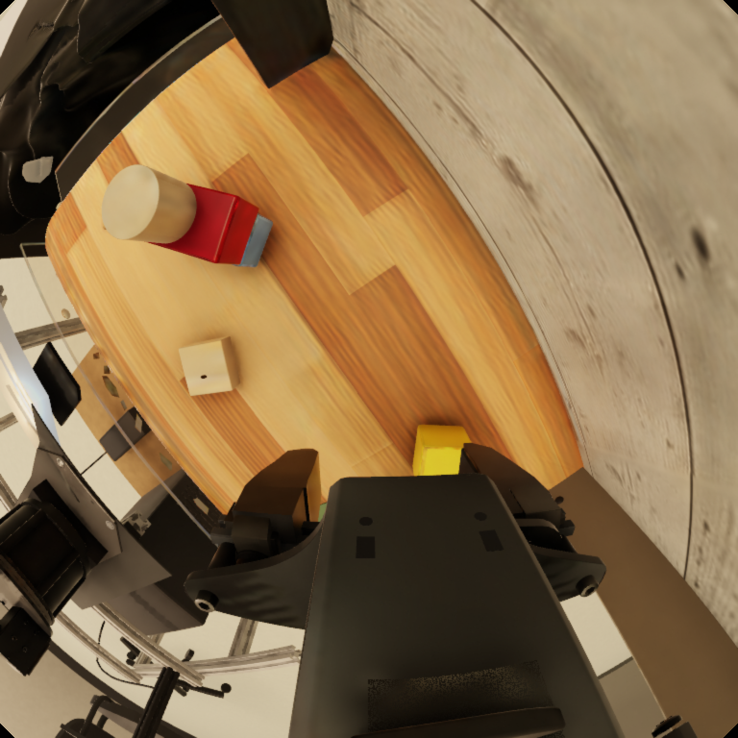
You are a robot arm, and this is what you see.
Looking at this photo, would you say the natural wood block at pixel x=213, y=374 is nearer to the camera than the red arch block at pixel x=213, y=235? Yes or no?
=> no
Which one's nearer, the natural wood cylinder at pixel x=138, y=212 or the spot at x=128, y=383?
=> the natural wood cylinder at pixel x=138, y=212
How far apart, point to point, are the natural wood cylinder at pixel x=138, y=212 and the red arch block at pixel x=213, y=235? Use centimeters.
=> 4 centimeters
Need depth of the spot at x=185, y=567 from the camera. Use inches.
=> 16 inches
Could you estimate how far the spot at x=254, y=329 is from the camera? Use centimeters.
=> 19 centimeters
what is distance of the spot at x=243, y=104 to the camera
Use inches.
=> 6 inches
